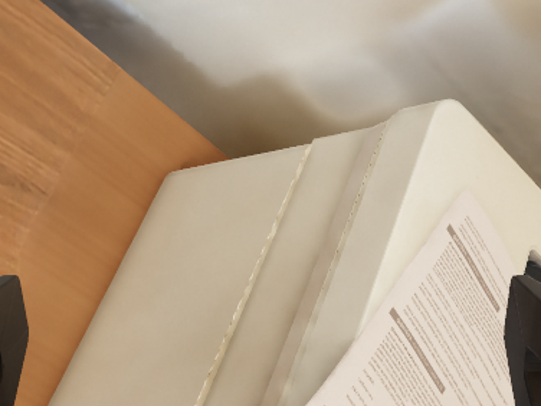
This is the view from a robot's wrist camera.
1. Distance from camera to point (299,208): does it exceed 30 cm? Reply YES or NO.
YES
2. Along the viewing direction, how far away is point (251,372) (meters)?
It's roughly 0.585 m from the lens.
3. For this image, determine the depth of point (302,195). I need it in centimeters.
About 66.1 cm.
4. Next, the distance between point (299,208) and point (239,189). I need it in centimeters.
About 8.4 cm apart.
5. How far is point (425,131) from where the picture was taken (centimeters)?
The depth is 58.1 cm.
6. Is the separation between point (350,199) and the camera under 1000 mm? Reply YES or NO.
YES
